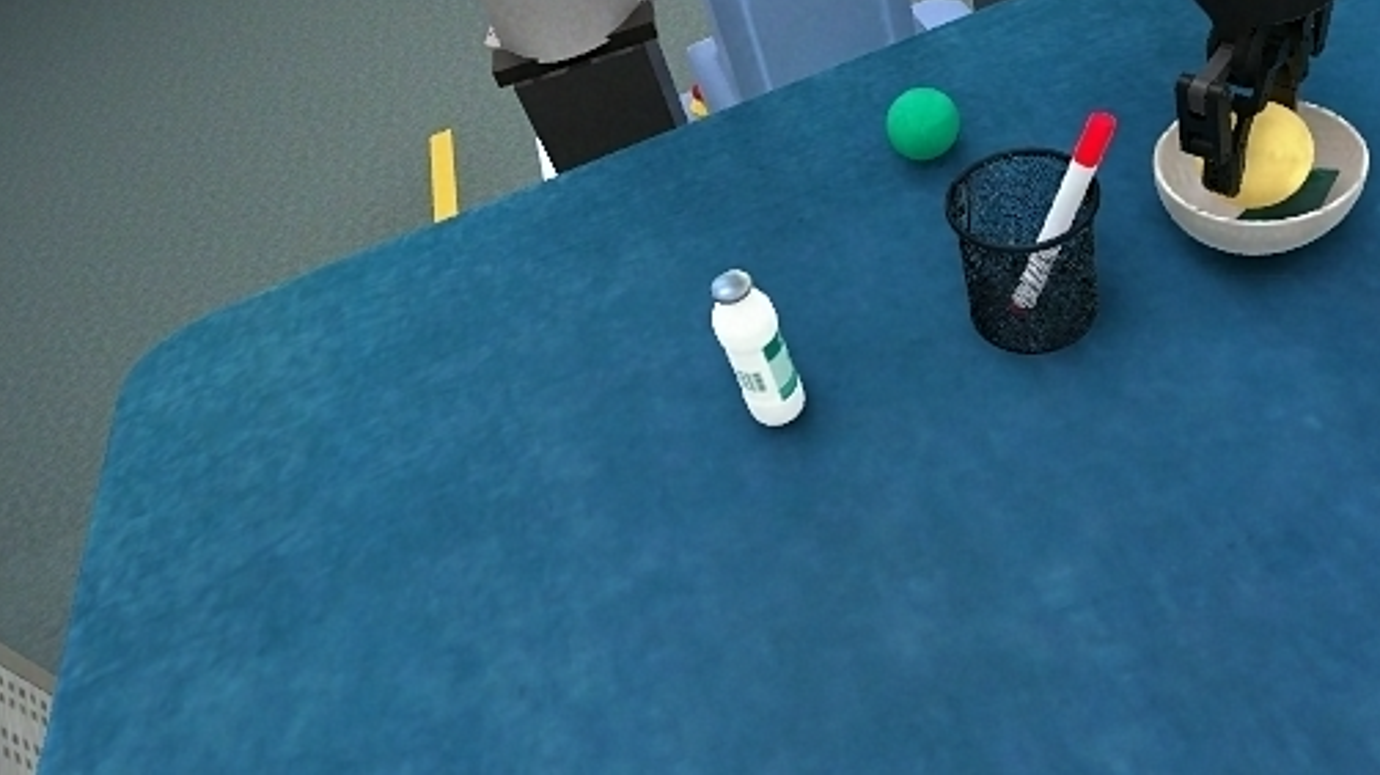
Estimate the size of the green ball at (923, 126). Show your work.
Actual size ≈ 5.3 cm
Edges: (923, 87), (923, 158)
Size in the image = 158 - 87 = 71 px
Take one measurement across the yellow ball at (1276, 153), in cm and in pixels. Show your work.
Actual size ≈ 6.0 cm
Edges: (1247, 208), (1297, 116)
Size in the image = sqrt((1297 - 1247)^2 + (208 - 116)^2) = 105 px
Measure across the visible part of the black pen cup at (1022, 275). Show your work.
Actual size ≈ 12.9 cm
Edges: (1022, 148), (1022, 354)
Size in the image = 354 - 148 = 206 px
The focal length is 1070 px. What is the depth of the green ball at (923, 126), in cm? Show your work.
Distance from the camera = focal length * actual size / size in the image = 1070 * 5.3 / 71 = 79.9 cm
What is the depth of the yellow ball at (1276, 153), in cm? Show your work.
Distance from the camera = focal length * actual size / size in the image = 1070 * 6.0 / 105 = 61.1 cm
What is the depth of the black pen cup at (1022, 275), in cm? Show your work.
Distance from the camera = focal length * actual size / size in the image = 1070 * 12.9 / 206 = 67.0 cm
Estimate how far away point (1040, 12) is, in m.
0.921
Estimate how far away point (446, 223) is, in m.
0.943
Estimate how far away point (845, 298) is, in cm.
75.1
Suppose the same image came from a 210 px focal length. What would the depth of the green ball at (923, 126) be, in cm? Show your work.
Distance from the camera = focal length * actual size / size in the image = 210 * 5.3 / 71 = 15.7 cm
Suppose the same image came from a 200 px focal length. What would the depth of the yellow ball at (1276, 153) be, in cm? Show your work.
Distance from the camera = focal length * actual size / size in the image = 200 * 6.0 / 105 = 11.4 cm
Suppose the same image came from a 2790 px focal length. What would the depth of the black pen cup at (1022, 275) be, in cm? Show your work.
Distance from the camera = focal length * actual size / size in the image = 2790 * 12.9 / 206 = 174.7 cm
